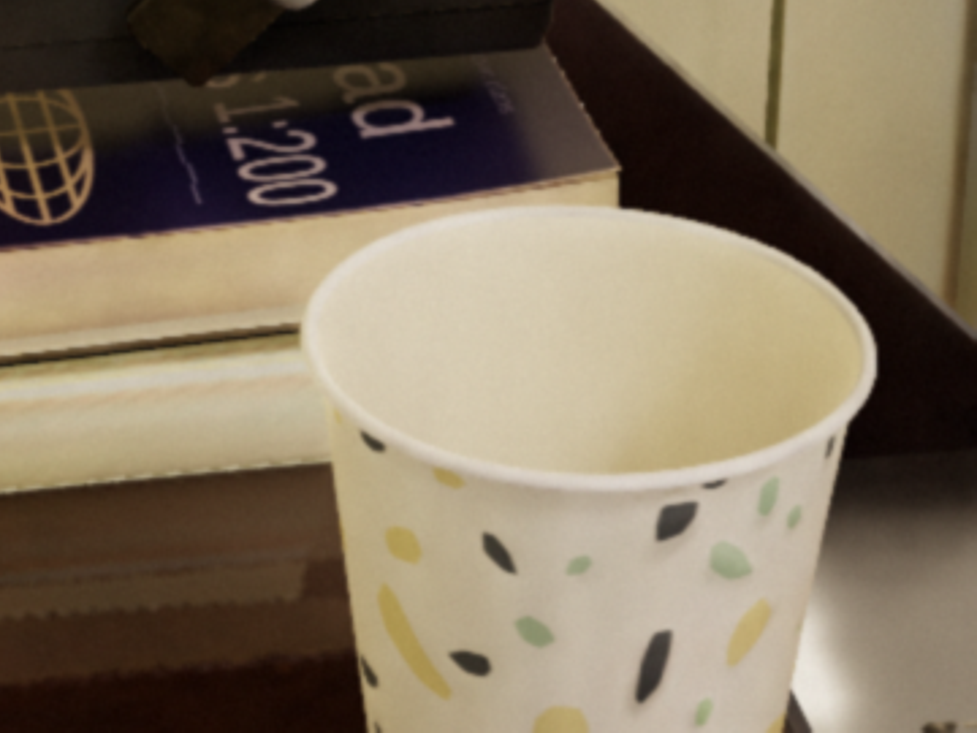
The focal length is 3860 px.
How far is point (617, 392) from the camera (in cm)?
65.3
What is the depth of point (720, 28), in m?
1.689
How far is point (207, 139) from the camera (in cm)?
79.6
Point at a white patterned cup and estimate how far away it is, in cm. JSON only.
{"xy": [565, 433], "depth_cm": 65.7}
